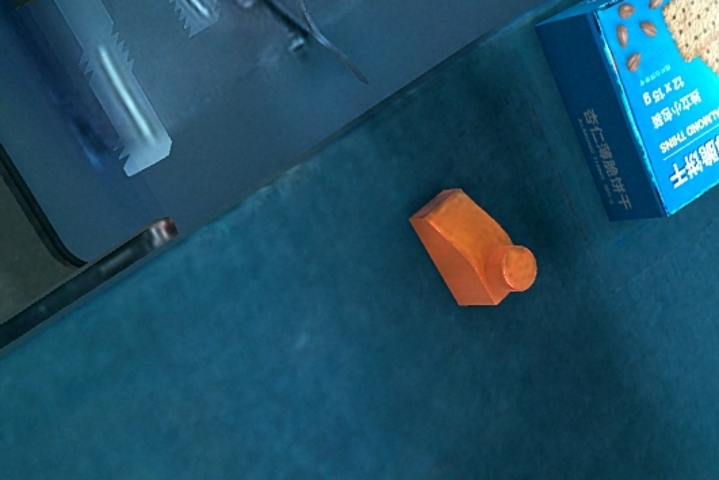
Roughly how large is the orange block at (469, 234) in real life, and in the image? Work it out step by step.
Actual size ≈ 7.3 cm
Edges: (443, 189), (505, 296)
Size in pixels = √((505 − 443)² + (296 − 189)²) = 124 px
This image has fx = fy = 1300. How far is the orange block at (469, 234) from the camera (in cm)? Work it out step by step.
Distance = focal length × actual size / size in pixels = 1300 × 7.3 / 124 = 76.5 cm
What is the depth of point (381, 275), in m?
0.747
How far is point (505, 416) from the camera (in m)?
0.792
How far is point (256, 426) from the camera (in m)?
0.695
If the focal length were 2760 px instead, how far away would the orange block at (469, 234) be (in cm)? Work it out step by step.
Distance = focal length × actual size / size in pixels = 2760 × 7.3 / 124 = 162.5 cm
